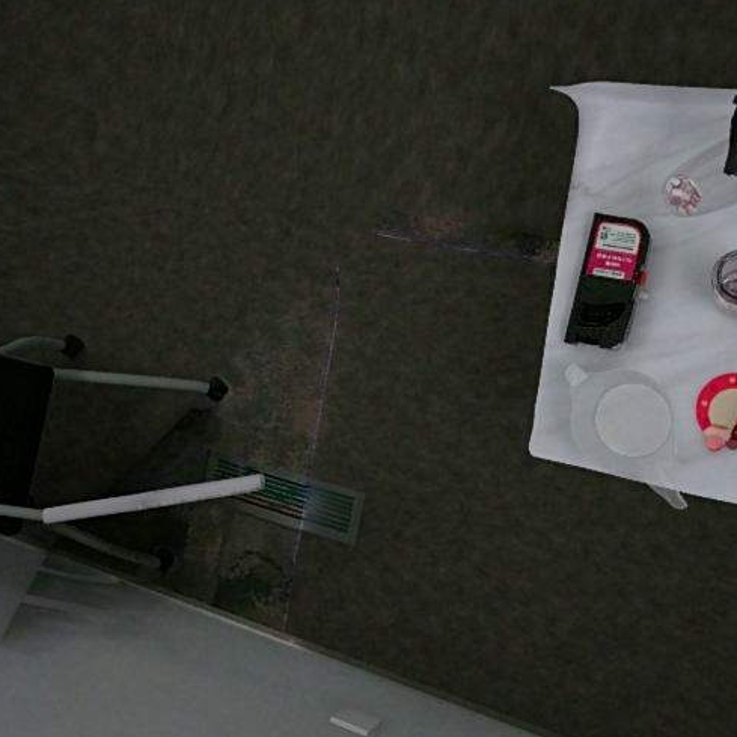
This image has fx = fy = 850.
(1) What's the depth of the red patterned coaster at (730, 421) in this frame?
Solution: about 130 cm
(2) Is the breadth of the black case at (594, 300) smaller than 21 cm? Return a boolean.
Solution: true
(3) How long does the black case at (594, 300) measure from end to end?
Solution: about 21 cm
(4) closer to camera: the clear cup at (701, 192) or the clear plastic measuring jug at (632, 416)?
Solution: the clear cup
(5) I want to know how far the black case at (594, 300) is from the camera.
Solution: about 136 cm
